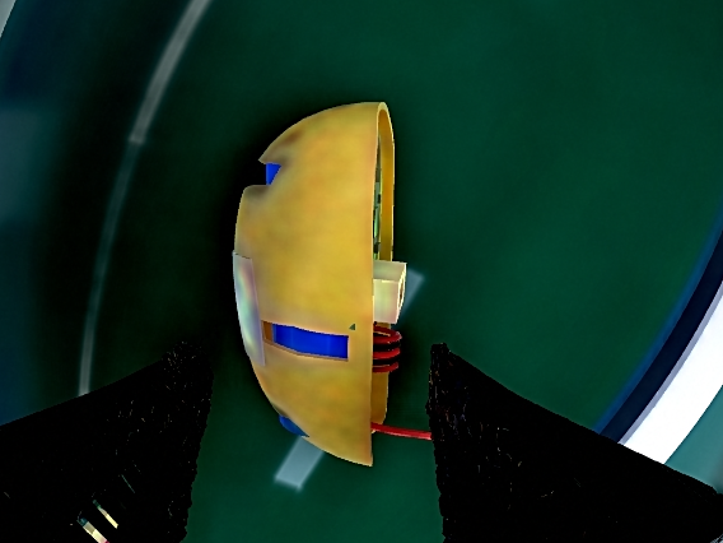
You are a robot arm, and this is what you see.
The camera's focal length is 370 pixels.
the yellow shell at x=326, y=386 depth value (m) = 0.08
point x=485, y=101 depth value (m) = 0.09
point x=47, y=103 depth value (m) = 0.08
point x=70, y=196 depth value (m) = 0.09
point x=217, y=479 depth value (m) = 0.12
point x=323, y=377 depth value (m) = 0.08
